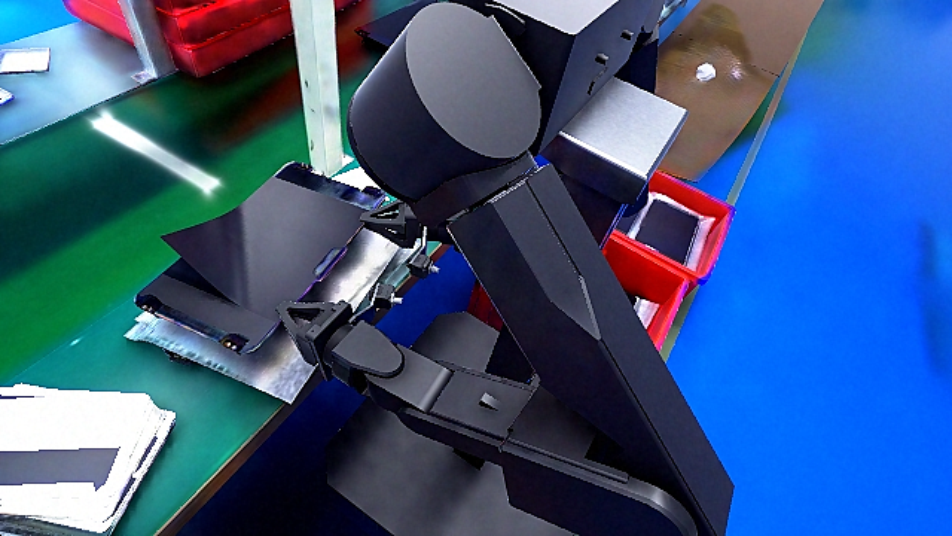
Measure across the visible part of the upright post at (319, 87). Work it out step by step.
Real span ~ 6.5 cm
Edges: (300, 89), (339, 85)
Span in the image = sqrt((339 - 300)**2 + (89 - 85)**2) = 39 px
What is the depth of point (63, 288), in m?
0.74
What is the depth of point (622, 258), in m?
1.71
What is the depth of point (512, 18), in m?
0.38
